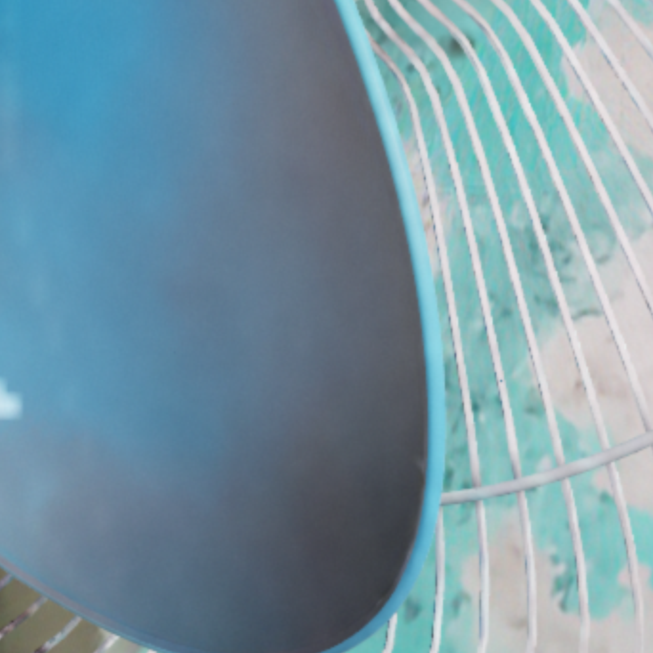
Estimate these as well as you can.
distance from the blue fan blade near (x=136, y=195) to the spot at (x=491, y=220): 53 cm.
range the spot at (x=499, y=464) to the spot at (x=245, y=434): 51 cm.
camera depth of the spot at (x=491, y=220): 74 cm.
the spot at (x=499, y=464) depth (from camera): 71 cm.
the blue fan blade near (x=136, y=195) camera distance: 23 cm.
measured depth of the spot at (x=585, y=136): 72 cm.
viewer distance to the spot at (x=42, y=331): 26 cm.
